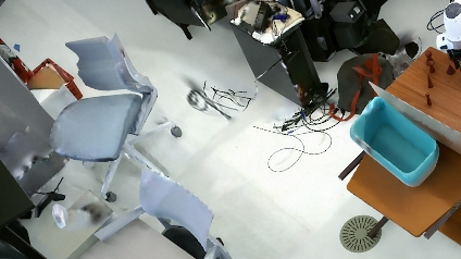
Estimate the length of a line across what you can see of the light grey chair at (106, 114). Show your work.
Actual span: about 64.3 cm
Opposite edges: (56, 152), (150, 83)
Apparent span = sqrt((150 - 56)^2 + (152 - 83)^2) = 117 px
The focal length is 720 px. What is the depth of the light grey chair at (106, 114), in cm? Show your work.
Distance = focal length * actual span / apparent span = 720 * 64.3 / 117 = 395.7 cm
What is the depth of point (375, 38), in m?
4.287
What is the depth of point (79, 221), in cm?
340.2
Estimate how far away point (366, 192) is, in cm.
307.4
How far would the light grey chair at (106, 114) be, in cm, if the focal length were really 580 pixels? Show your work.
Distance = focal length * actual span / apparent span = 580 * 64.3 / 117 = 318.8 cm
